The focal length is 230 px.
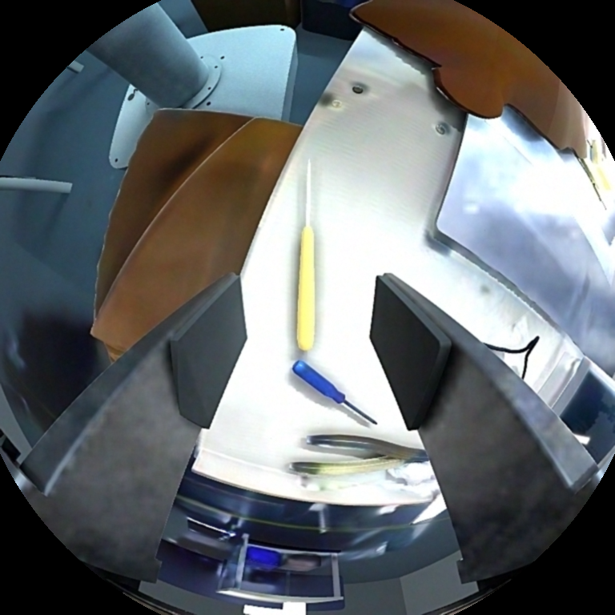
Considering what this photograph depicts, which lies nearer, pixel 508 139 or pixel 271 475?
pixel 508 139

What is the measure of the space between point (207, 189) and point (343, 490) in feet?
1.169

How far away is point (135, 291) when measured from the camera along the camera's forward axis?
23.2cm

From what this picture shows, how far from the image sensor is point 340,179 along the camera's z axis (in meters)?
0.139

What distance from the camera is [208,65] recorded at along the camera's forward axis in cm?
36.1

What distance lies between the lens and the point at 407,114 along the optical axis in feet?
0.399

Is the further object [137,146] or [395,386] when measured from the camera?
[137,146]

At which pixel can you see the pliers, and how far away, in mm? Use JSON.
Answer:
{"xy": [395, 458], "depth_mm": 196}

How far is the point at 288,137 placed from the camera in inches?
7.46

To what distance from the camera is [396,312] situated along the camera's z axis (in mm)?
67

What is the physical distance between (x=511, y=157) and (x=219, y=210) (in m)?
0.284

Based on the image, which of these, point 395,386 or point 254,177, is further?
point 254,177

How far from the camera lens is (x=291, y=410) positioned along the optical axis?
188 millimetres

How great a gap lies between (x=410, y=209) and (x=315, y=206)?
67 millimetres

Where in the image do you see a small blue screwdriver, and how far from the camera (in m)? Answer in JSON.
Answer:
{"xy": [314, 379], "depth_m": 0.166}

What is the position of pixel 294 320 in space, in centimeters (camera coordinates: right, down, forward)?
(-0.9, 0.9, 16.6)

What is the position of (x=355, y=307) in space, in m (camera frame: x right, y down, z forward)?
(0.033, 0.000, 0.163)

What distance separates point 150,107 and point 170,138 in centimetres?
50.8

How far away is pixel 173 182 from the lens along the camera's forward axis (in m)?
0.216
